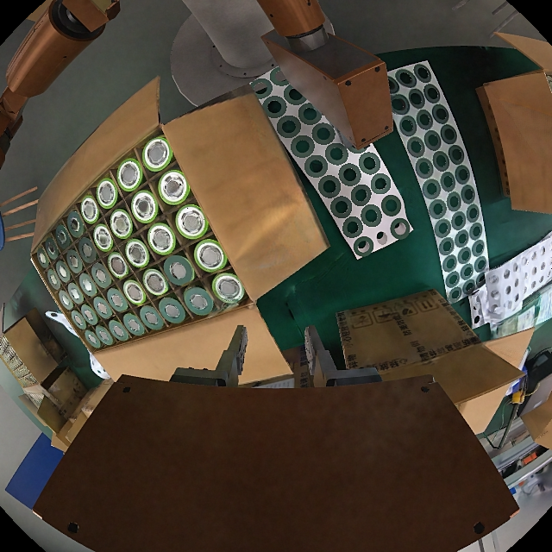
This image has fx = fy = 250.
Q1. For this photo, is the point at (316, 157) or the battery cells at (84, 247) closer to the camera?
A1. the battery cells at (84, 247)

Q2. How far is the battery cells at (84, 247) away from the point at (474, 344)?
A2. 49.3 cm

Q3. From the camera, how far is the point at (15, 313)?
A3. 55.4 cm

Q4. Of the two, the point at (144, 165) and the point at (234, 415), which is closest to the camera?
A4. the point at (234, 415)

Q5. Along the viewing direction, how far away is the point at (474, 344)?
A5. 23.2 cm

